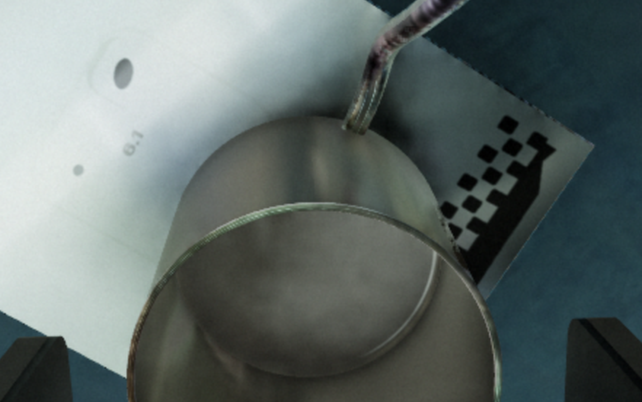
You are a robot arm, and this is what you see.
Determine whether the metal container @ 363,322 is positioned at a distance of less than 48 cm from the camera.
Yes.
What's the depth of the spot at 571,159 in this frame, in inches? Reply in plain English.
The spot at 571,159 is at a depth of 8.5 in.
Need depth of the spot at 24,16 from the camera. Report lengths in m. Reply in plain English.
The camera sees the spot at 24,16 at a depth of 0.203 m.
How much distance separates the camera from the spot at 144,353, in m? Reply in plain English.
The camera sees the spot at 144,353 at a depth of 0.157 m.
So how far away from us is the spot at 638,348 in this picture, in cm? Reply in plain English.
Looking through the camera, the spot at 638,348 is about 12.6 cm away.
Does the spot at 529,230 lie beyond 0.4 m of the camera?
No.
